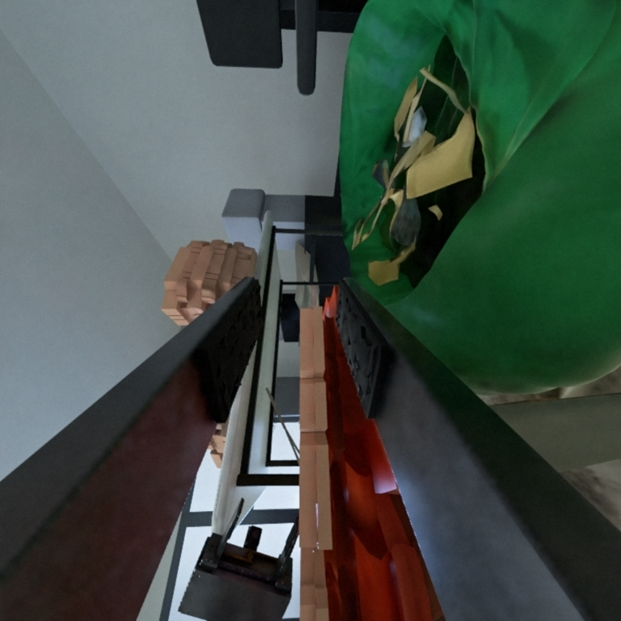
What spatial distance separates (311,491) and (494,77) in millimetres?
490

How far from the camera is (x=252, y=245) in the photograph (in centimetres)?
169.7

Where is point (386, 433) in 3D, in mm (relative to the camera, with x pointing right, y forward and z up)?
(16, 44, -27)

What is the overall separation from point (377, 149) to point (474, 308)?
625mm

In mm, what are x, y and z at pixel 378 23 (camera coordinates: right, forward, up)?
(136, 406, 578)

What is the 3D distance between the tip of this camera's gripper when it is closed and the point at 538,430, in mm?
246

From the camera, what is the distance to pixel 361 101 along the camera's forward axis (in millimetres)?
541

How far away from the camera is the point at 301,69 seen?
0.809 metres

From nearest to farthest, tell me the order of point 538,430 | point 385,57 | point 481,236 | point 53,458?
point 53,458 < point 538,430 < point 481,236 < point 385,57

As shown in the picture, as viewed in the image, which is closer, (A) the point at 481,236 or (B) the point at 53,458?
(B) the point at 53,458

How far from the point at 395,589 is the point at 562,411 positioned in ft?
0.668

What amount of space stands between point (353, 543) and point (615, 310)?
1.151 ft

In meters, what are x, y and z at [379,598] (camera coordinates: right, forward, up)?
(0.038, 0.112, -0.160)

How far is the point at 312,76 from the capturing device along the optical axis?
2.707 feet

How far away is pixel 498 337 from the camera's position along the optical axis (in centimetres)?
30.0

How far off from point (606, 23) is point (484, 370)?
0.383 metres

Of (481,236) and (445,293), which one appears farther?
(445,293)

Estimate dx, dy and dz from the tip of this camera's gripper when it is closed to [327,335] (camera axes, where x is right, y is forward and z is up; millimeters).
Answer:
(20, 98, -27)

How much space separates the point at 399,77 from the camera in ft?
1.595

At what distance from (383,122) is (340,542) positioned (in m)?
0.855

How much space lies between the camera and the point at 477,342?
12.64 inches

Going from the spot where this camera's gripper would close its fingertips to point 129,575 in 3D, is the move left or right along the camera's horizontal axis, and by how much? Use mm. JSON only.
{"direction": "left", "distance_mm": 17}

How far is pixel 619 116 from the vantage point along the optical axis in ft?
0.495

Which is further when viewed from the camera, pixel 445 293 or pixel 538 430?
pixel 445 293

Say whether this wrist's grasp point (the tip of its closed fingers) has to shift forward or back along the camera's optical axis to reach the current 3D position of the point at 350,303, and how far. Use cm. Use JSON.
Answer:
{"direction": "back", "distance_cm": 2.5}

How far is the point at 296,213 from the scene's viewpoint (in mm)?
1609

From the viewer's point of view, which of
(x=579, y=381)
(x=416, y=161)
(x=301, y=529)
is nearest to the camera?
(x=301, y=529)
